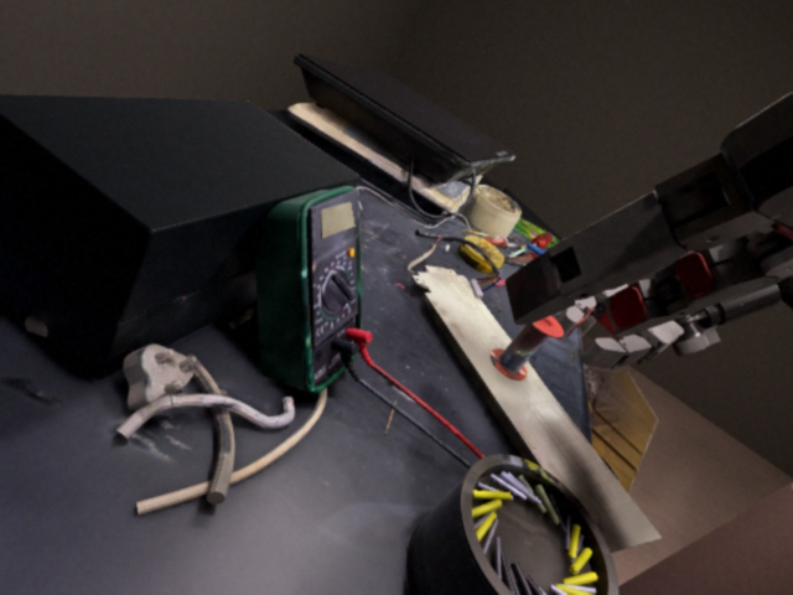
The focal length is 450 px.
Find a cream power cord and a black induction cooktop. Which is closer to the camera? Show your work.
Cream power cord: pixel (300, 431), depth ~ 32.4 cm
Black induction cooktop: pixel (414, 136), depth ~ 69.3 cm
Compare the depths: 32.4 < 69.3
Answer: cream power cord
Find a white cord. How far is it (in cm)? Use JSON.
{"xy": [131, 427], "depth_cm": 27.0}
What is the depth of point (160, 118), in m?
0.33
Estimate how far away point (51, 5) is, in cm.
119.4
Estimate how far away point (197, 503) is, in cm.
26.4
